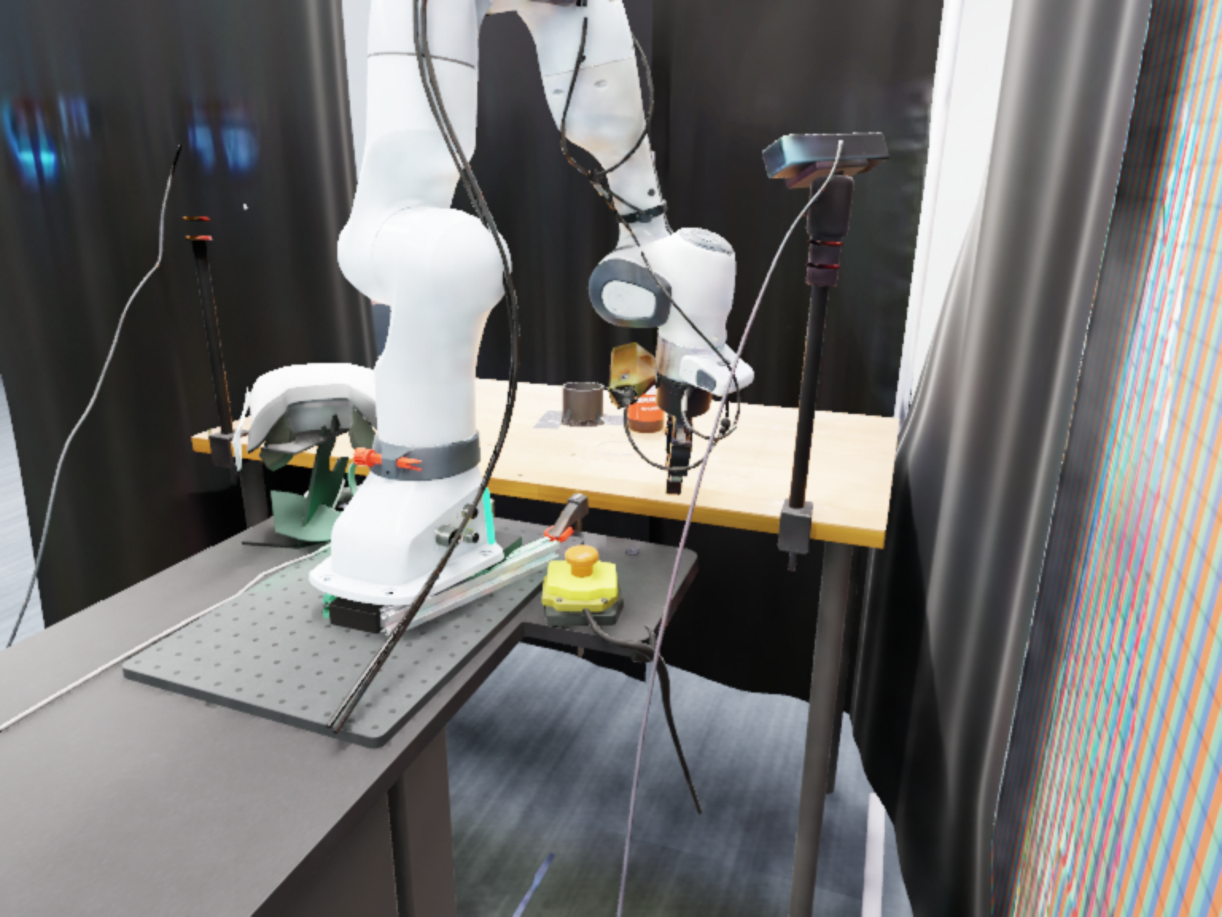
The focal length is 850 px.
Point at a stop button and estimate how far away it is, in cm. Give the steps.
Position in the image: (591, 585)
Endpoints: (582, 546), (582, 625)
Size in the image = 625 - 546 = 79 px
Actual size ≈ 8.8 cm
Distance from the camera = focal length · actual size / size in the image = 850 · 8.8 / 79 = 94.7 cm
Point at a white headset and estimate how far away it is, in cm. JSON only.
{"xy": [293, 394], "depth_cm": 107.8}
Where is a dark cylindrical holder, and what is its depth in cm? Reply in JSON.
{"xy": [591, 397], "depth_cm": 160.8}
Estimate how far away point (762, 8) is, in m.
1.789
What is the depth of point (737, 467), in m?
1.400
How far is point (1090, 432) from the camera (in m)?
1.063
